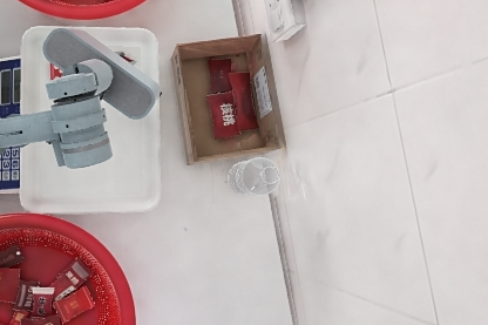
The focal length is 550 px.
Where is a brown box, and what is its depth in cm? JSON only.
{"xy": [188, 63], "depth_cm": 102.0}
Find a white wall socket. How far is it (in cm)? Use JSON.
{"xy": [282, 18], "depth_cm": 79.8}
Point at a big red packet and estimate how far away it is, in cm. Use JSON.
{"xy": [6, 289], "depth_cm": 90.9}
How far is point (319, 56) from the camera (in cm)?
75.7
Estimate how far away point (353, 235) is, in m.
0.737
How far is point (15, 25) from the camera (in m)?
0.983
